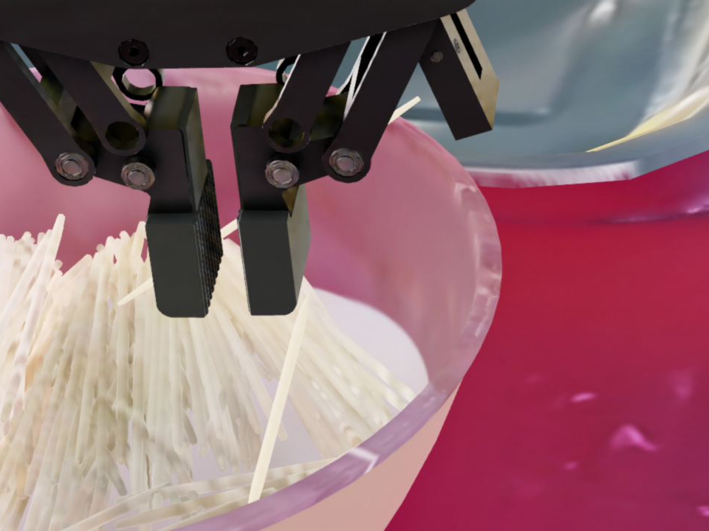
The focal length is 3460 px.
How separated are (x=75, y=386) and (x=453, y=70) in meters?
0.11

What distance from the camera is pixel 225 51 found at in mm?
508

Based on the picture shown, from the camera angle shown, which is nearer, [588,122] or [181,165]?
[181,165]

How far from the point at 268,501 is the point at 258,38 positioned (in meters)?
0.07

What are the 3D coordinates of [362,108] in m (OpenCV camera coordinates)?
(0.001, -0.023, 0.515)

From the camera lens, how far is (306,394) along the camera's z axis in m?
0.58

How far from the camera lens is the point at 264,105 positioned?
0.53 m

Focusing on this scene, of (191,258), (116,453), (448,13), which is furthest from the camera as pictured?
(116,453)

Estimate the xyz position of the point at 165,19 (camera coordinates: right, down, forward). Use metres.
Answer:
(-0.028, -0.036, 0.506)

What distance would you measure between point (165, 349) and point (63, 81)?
92 mm

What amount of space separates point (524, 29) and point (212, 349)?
4.98 inches

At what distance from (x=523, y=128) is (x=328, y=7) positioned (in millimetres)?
165

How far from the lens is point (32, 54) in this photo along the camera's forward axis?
21.06 inches

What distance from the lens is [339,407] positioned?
1.909ft

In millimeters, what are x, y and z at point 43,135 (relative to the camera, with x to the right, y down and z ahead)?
(-47, -20, 524)

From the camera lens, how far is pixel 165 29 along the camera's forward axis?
0.51 metres

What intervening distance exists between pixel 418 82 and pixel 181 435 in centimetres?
12.6

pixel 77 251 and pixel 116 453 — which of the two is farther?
pixel 77 251

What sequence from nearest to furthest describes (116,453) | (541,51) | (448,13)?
(448,13) → (116,453) → (541,51)

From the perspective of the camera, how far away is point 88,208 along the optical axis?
63.7 centimetres

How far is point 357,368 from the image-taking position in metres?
0.59

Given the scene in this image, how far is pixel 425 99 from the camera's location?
0.67 metres
